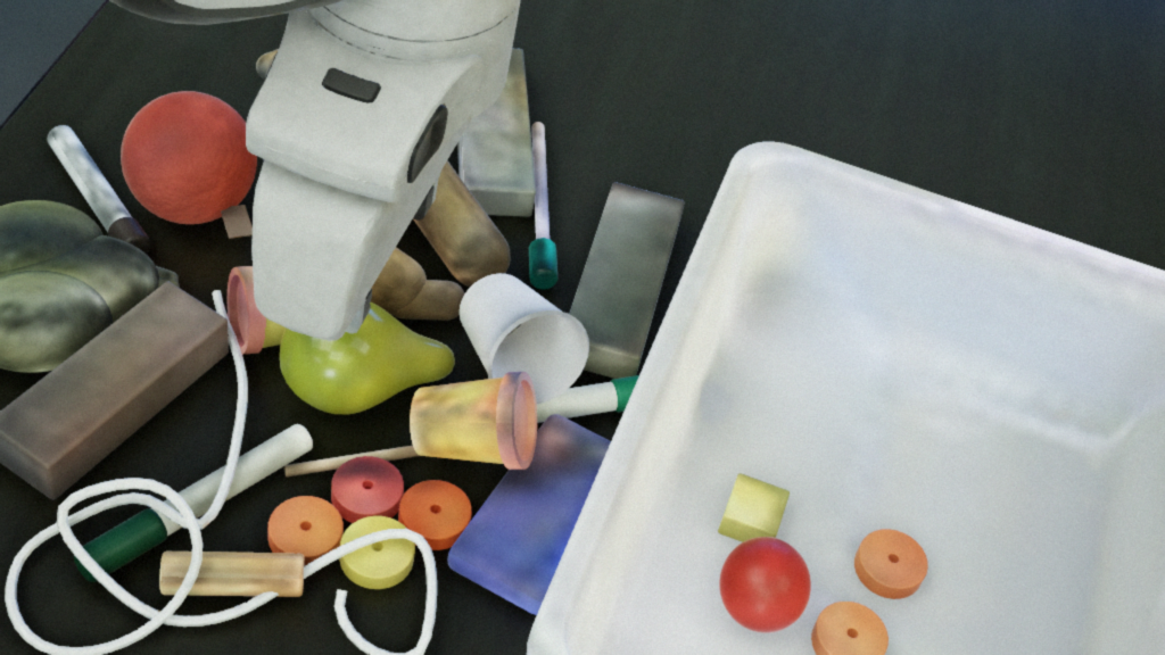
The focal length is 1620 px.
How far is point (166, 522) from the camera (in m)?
0.77
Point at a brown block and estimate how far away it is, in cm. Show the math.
Location: (80, 434)
Edge pixels: (10, 470), (205, 304)
Size in pixels = sqrt((205 - 10)**2 + (470 - 304)**2) = 256 px
Actual size ~ 12.8 cm
Depth = focal length * actual size / size in pixels = 1620 * 12.8 / 256 = 81.0 cm
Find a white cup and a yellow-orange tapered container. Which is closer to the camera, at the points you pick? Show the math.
White cup: pixel (527, 326), depth ~ 89.0 cm
Yellow-orange tapered container: pixel (490, 421), depth ~ 79.3 cm
Compare the depths: 79.3 < 89.0
Answer: yellow-orange tapered container
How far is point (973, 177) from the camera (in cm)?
104.7
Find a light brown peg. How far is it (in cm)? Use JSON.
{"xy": [246, 575], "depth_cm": 75.5}
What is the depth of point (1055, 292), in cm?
88.3
